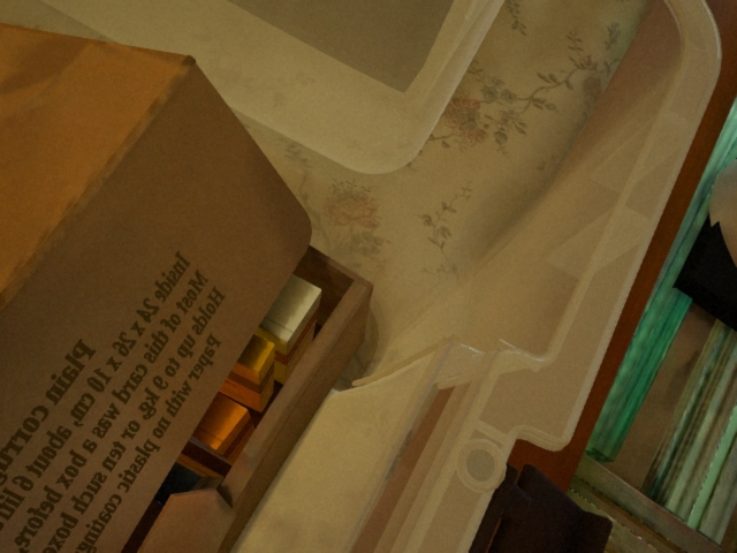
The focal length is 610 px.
Prompt: is the spot at pixel x=705, y=494 further away than 20cm from cam
1: Yes
2: No
Response: 1

Prompt: is the spot at pixel x=85, y=498 further away than 40cm from cam
1: No
2: Yes
Response: 1

Prompt: is the spot at pixel x=51, y=171 further away than 30cm from cam
1: No
2: Yes
Response: 1

